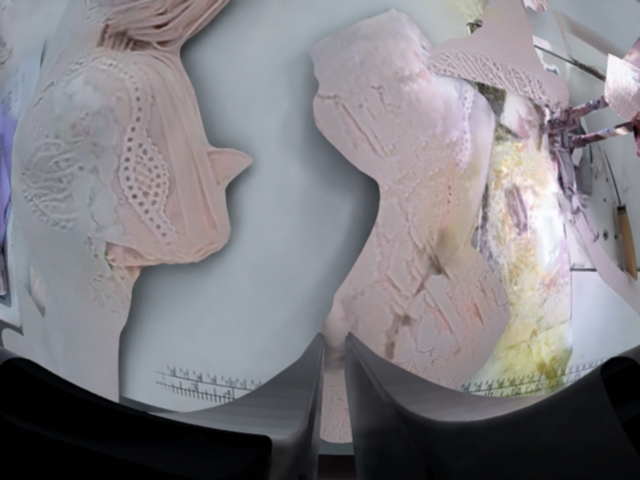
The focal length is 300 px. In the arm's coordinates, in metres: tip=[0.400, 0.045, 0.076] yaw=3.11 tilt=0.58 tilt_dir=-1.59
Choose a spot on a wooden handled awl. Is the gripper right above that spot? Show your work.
Wooden handled awl: pixel (630, 259)
Where the gripper would land: (329, 307)
Gap right in the picture ≈ 0.261 m
Gap up in the picture ≈ 0.024 m
Picture right, in the arm's axes = (cos(yaw), sin(yaw)) = (cos(3.11), sin(3.11)) = (-1.000, 0.032)
Picture up, in the arm's axes = (-sin(yaw), cos(yaw)) = (-0.032, -1.000)
Move = gap right × picture right + gap up × picture up = 0.261 × (-1.000, 0.032) + 0.024 × (-0.032, -1.000) = (-0.262, -0.016) m
Goal = tip + move = (0.400, 0.045) + (-0.262, -0.016) = (0.138, 0.029) m
Length of the move = √((-0.262)² + (-0.016)²) = 0.262 m
Lined up (within 0.02 m)? 0.262 ≥ 0.02, so no
